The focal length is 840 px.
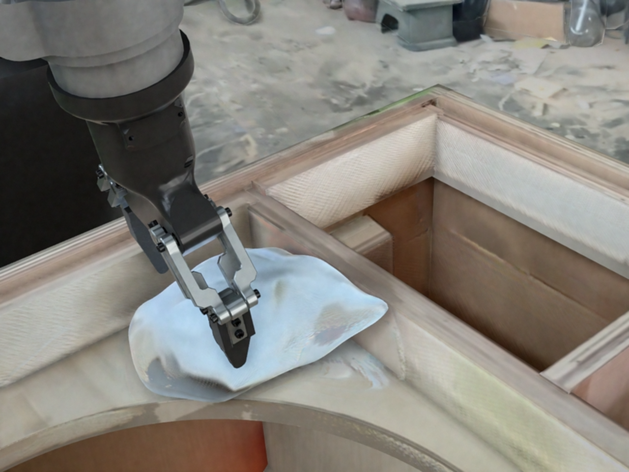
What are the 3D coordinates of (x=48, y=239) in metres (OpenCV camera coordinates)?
(-0.230, 0.003, 0.729)

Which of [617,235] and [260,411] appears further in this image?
[617,235]

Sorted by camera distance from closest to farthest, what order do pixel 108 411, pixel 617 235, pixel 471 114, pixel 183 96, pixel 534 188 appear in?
pixel 108 411, pixel 617 235, pixel 534 188, pixel 471 114, pixel 183 96

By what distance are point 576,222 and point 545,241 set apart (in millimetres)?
59

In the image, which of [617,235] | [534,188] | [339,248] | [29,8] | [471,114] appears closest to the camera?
[29,8]

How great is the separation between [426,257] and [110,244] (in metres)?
0.345

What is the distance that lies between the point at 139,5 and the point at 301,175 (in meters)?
0.297

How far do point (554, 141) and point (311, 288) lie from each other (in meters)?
0.251

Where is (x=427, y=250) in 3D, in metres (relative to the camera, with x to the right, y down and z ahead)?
(0.108, 0.014, 0.807)

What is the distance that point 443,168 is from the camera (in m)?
0.723

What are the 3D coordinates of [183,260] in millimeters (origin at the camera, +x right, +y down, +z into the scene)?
(-67, 12, 429)

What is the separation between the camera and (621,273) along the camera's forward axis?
2.011 feet

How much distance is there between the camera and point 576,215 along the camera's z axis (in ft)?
2.052

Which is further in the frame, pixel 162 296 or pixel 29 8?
pixel 162 296

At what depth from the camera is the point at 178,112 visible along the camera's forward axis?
40.7 centimetres

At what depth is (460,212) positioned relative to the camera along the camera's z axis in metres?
0.755

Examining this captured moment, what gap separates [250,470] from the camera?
77.8 centimetres

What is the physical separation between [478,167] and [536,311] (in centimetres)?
13.9

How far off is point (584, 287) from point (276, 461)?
0.316m

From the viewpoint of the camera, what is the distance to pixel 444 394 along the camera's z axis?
1.646 feet

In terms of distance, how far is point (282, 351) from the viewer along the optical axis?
0.518 meters

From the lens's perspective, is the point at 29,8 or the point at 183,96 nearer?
the point at 29,8

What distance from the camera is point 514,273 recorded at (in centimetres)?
73.0
